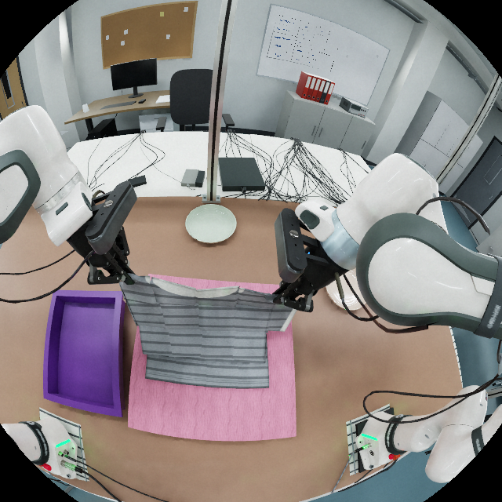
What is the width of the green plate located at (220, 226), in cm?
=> Roughly 20.1 centimetres
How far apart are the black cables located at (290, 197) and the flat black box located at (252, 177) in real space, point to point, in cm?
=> Roughly 21.1 centimetres
